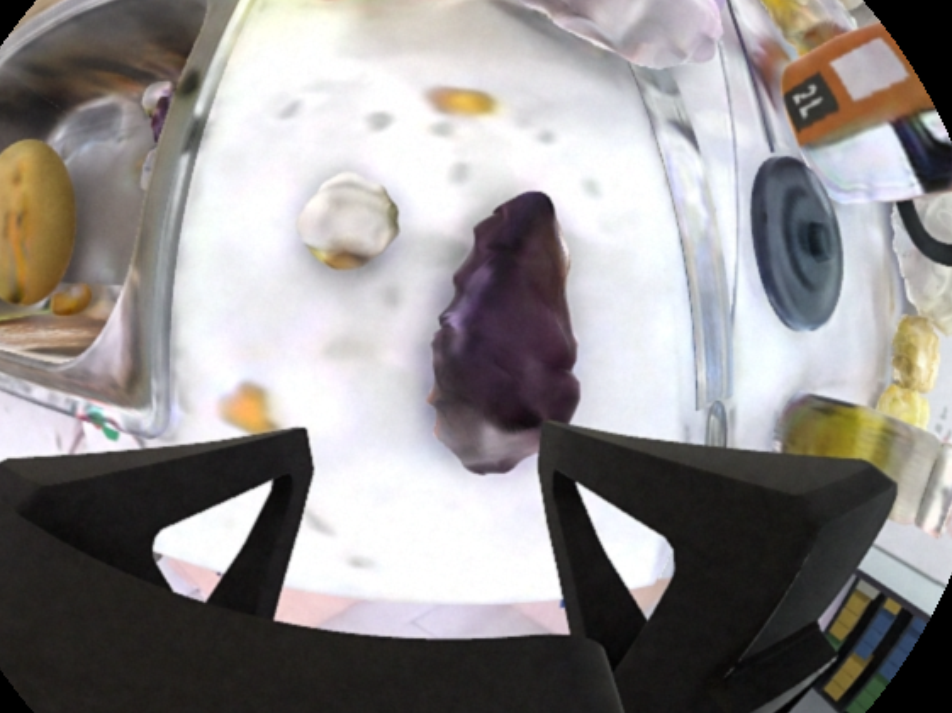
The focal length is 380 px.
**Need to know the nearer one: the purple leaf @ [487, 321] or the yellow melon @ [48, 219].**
The purple leaf.

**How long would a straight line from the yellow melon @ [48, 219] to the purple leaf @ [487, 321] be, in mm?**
467 mm.

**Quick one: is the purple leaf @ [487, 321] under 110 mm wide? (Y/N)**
Y.

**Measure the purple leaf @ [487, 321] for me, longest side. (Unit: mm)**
116 mm.

